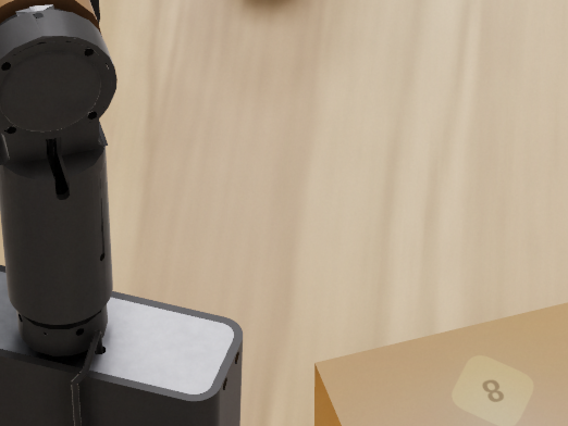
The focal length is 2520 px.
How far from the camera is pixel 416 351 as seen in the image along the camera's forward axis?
1.148 metres

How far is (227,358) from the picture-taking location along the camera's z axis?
1010 millimetres

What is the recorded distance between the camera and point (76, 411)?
3.313ft

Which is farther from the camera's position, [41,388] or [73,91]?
[41,388]

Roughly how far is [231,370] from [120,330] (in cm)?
4.9

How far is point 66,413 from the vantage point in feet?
3.353

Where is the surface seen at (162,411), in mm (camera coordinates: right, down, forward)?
(-48, 79, 1002)

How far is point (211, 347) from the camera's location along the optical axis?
39.93 inches

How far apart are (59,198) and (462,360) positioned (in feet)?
0.873

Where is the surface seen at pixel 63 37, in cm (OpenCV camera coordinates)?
(-8.0, -6.4, 91.3)

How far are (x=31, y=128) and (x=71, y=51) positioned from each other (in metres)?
0.037

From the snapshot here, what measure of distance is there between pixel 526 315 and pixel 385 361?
7.1 cm

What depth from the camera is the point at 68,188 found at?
98.1 cm

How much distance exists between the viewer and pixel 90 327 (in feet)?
3.301

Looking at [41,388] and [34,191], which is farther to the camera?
[41,388]

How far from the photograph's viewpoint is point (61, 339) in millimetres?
1004
